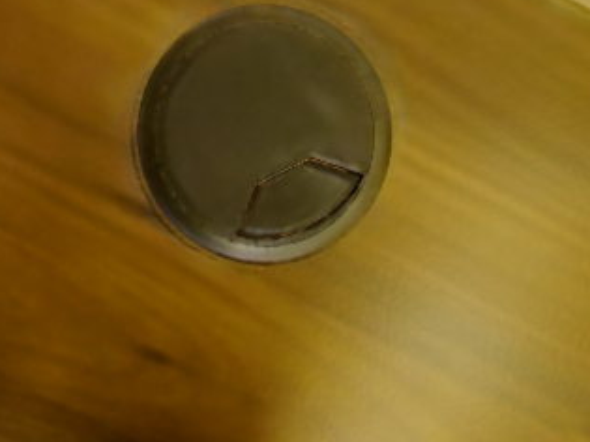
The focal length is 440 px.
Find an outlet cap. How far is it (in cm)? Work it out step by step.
Position in the image: (326, 188)
Endpoints: (239, 227), (349, 172)
Apparent size = sqrt((349 - 239)^2 + (227 - 172)^2) = 123 px
Actual size ≈ 3.4 cm
Distance from the camera = focal length * actual size / apparent size = 440 * 3.4 / 123 = 12.2 cm
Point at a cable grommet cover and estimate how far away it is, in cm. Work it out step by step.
Position in the image: (334, 111)
Endpoints: (264, 3), (264, 265)
Apparent size = 265 - 3 = 262 px
Actual size ≈ 7.1 cm
Distance from the camera = focal length * actual size / apparent size = 440 * 7.1 / 262 = 11.9 cm
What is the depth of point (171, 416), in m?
0.132
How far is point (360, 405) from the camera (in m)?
0.130
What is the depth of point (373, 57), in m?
0.120
